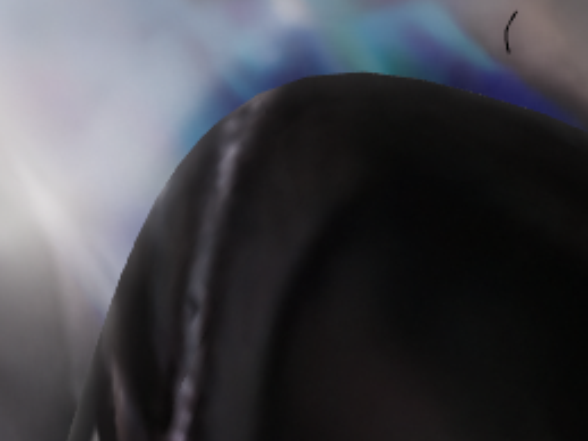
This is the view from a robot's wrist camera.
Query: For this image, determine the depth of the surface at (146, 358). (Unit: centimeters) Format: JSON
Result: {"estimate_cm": 18.3}
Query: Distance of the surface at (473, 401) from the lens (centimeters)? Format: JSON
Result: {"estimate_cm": 17.2}
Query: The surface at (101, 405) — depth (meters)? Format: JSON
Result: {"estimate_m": 0.196}
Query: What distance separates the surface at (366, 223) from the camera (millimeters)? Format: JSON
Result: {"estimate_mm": 165}
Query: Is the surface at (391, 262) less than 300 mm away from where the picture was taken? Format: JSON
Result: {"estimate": true}
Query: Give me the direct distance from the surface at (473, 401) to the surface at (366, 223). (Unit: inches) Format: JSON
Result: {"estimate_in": 1.1}
